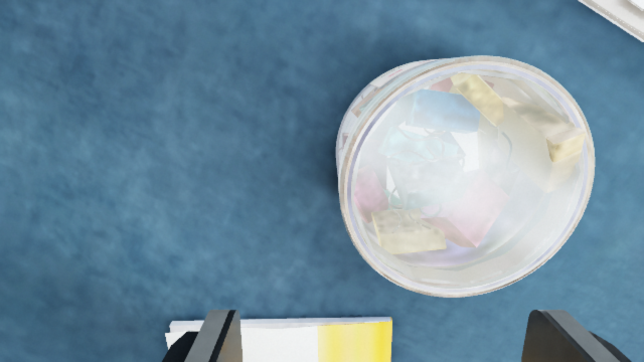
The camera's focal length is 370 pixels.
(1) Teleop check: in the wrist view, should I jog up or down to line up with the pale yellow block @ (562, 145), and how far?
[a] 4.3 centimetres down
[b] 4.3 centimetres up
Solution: [b] 4.3 centimetres up
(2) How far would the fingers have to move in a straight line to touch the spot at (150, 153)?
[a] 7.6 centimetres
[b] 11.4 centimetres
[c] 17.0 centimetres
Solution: [c] 17.0 centimetres
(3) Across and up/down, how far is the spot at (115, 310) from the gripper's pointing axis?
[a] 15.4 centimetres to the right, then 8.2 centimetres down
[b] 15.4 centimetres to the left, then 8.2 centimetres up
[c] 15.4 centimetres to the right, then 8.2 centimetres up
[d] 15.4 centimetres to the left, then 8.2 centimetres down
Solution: [d] 15.4 centimetres to the left, then 8.2 centimetres down
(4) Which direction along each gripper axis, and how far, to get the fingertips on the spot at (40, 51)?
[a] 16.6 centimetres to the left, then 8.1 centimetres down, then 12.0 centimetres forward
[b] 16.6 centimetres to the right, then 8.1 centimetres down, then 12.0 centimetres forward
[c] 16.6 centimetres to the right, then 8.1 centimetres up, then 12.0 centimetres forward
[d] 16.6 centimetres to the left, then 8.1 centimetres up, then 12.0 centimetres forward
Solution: [d] 16.6 centimetres to the left, then 8.1 centimetres up, then 12.0 centimetres forward
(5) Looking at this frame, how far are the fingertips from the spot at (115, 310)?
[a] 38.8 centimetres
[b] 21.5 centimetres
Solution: [b] 21.5 centimetres
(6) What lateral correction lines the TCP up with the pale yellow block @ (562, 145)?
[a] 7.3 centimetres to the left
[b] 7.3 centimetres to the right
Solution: [b] 7.3 centimetres to the right
